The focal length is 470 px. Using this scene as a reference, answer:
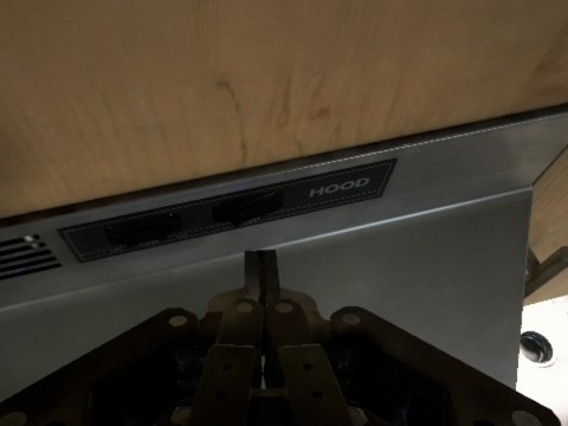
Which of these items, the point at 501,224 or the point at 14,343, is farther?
the point at 501,224

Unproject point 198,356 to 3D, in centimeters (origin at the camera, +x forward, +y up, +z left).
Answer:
(13.3, -4.1, 2.4)

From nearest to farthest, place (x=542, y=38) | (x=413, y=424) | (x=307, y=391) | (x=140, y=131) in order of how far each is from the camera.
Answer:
(x=307, y=391) < (x=413, y=424) < (x=140, y=131) < (x=542, y=38)

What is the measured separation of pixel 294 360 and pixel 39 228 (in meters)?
0.119

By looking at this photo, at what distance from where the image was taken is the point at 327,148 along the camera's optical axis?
196 mm

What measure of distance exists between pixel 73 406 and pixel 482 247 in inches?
8.91

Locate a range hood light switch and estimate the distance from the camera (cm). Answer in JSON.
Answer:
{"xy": [241, 215], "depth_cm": 20.2}

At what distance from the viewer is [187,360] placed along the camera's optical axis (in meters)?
0.132

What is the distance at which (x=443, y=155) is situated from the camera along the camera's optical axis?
220mm

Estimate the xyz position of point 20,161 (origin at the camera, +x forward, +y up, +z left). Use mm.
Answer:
(151, 17, 87)

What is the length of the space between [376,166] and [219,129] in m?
0.077

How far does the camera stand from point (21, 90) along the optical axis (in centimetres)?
12.9

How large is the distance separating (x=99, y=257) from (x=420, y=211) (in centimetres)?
16.7

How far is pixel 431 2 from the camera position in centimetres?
14.8

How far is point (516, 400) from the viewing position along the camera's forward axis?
0.364 ft

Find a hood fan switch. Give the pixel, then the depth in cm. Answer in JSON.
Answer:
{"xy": [135, 239], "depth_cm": 19.5}

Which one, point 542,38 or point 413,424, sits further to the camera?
point 542,38

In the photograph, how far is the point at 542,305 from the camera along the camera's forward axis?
1.379 metres

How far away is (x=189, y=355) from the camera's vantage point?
0.132m
